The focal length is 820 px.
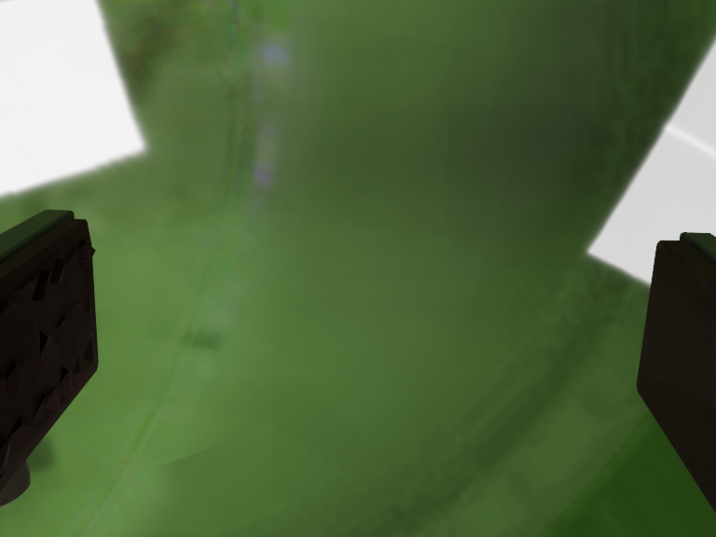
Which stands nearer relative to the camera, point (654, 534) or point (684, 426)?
point (684, 426)

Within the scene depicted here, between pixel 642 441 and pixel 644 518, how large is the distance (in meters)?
0.017

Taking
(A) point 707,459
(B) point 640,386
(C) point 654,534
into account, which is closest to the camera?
(A) point 707,459

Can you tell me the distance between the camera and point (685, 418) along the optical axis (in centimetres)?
8.4

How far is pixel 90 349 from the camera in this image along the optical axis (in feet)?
0.322

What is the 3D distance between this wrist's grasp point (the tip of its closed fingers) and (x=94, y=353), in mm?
34

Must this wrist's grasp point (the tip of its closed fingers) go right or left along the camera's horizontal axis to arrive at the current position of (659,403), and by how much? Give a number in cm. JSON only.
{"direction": "right", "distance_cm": 3.2}

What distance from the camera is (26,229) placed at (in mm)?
89

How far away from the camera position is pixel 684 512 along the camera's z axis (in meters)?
0.164

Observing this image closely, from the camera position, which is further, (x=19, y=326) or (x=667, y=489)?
(x=667, y=489)

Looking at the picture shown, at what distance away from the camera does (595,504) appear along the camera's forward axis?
0.599ft

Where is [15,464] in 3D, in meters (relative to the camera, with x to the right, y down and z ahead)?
(-0.033, 0.019, 0.079)

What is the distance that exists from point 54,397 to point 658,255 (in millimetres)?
68

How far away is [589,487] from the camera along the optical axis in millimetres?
186

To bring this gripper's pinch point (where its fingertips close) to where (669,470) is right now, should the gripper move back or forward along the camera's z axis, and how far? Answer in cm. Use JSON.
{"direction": "forward", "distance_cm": 7.3}

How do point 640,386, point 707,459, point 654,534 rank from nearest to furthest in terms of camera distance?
1. point 707,459
2. point 640,386
3. point 654,534

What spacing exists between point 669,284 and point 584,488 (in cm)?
10.9

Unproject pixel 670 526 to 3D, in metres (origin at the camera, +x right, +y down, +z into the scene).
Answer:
(0.063, 0.052, 0.165)

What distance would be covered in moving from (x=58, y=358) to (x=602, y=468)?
0.135 m

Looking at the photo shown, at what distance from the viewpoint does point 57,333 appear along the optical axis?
3.46 inches

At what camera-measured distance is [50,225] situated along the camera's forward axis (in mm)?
92

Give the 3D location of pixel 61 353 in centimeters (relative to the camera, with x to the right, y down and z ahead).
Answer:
(-3.3, 0.9, 9.1)

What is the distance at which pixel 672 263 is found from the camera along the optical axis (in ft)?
0.294

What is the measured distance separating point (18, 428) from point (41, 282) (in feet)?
0.048

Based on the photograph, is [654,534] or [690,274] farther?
[654,534]

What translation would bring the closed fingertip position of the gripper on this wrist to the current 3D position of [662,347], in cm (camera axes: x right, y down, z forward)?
(3.2, 0.4, -0.7)
